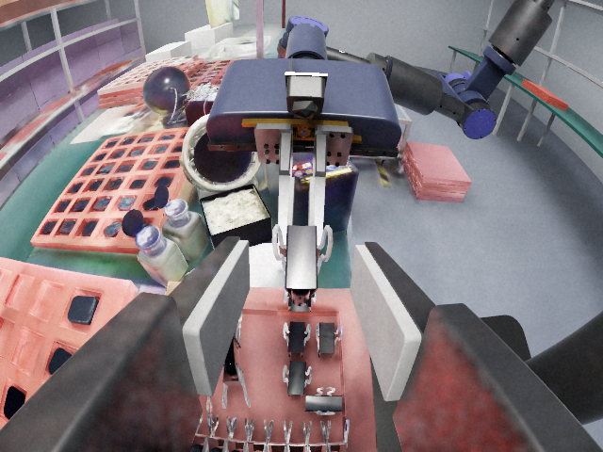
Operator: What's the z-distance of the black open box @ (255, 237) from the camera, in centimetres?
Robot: 43.9 cm
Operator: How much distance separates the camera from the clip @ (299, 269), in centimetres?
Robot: 12.6 cm
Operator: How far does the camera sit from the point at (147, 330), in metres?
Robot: 0.030 m
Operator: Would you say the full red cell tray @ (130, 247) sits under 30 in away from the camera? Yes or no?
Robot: Yes
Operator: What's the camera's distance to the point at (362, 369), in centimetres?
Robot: 23.2 cm
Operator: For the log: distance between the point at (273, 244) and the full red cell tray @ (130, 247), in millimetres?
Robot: 419 mm
